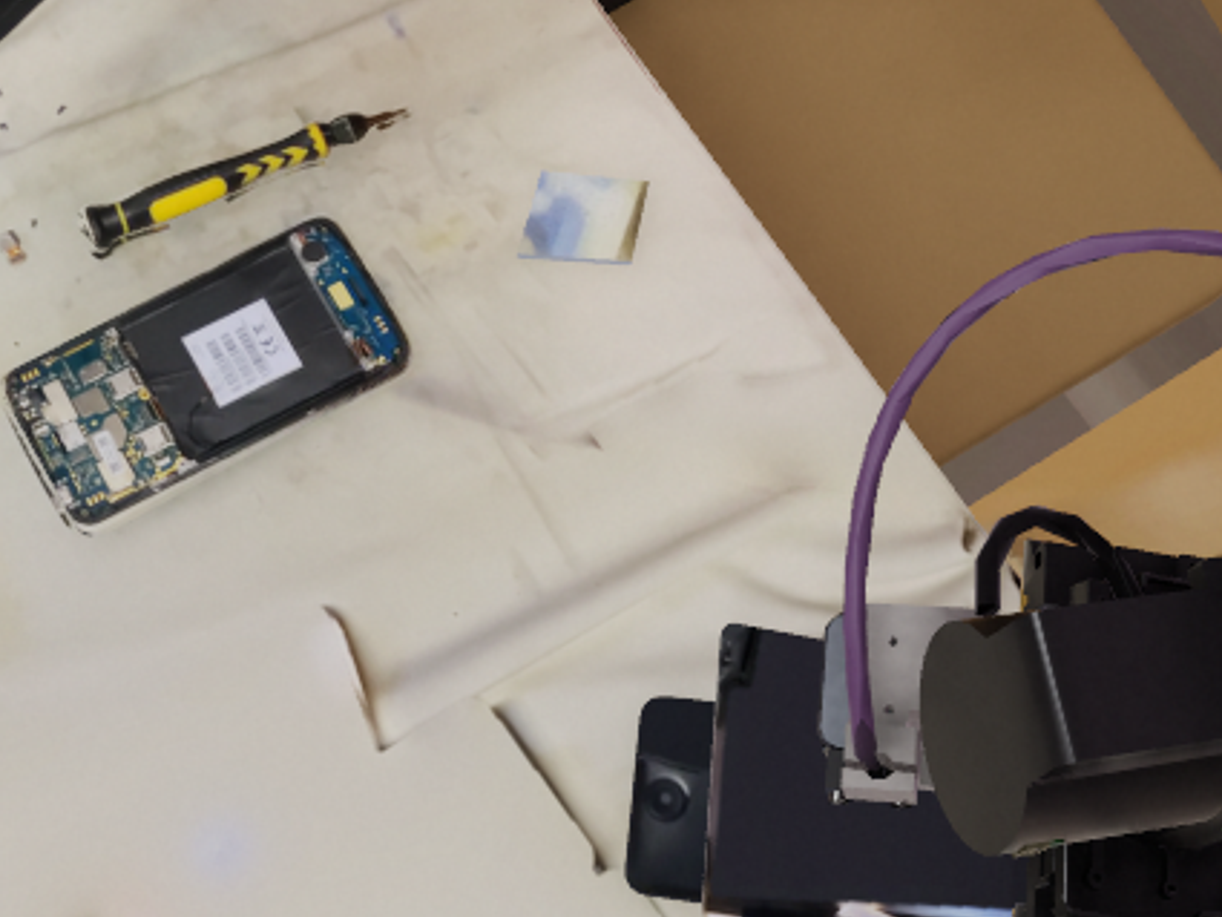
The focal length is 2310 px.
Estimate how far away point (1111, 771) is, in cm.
53.8
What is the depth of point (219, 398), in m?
0.84
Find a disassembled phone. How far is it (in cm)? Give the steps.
Position in the image: (294, 288)
Edges: (40, 462), (373, 279)
Apparent span = sqrt((373 - 40)**2 + (462 - 279)**2) = 380 px
True span ~ 13.8 cm
Depth = focal length * true span / apparent span = 2310 * 13.8 / 380 = 83.9 cm
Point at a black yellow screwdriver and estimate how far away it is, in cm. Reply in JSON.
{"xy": [176, 188], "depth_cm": 86.3}
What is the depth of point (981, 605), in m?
0.56
